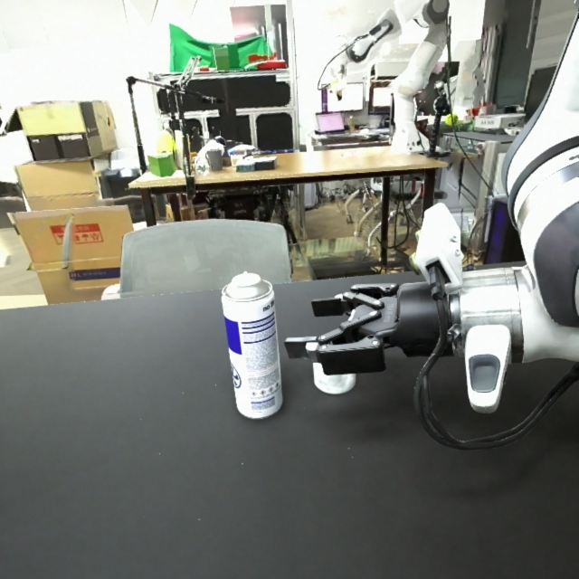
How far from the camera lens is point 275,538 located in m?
0.369

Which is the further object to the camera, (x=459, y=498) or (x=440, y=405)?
(x=440, y=405)

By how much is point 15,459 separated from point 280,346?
37.0 centimetres

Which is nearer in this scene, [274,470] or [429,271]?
[429,271]

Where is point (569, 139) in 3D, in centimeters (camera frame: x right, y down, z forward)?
(21.1, -11.3, 30.5)

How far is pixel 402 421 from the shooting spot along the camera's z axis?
492 millimetres

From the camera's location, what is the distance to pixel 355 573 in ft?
1.110

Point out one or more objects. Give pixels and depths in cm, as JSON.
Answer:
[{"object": "white spray can", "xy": [253, 370], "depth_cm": 47.3}]

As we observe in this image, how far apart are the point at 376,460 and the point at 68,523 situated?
1.041ft

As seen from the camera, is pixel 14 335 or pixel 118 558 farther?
pixel 14 335

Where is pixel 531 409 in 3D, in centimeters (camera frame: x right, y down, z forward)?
(29.7, 14.7, 49.7)

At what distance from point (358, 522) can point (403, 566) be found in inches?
2.03

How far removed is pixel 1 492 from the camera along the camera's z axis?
43.2cm

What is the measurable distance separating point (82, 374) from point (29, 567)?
29.9 cm

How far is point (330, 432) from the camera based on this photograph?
18.96 inches

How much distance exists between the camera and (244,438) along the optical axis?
482mm

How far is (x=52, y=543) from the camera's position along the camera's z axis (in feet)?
1.239

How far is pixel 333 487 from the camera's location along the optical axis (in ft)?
1.359
